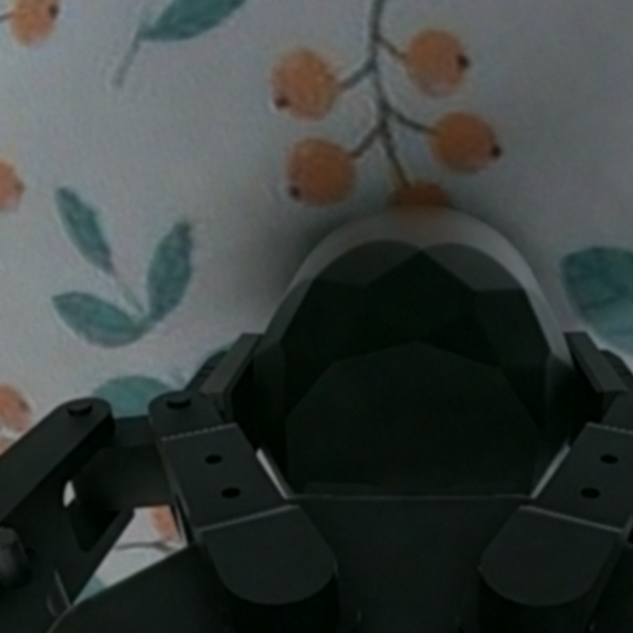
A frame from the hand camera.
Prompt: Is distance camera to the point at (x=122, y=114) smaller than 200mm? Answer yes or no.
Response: yes

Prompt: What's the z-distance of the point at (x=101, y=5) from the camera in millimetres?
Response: 159mm

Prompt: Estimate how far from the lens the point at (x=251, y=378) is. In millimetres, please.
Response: 135mm

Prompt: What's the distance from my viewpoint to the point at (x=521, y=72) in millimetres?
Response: 147mm

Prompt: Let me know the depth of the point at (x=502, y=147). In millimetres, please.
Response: 155mm

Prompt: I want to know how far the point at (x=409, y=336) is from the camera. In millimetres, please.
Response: 106mm

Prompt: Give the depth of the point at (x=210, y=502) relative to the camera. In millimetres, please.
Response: 75mm

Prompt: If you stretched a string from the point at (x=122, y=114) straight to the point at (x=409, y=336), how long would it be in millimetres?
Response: 115mm

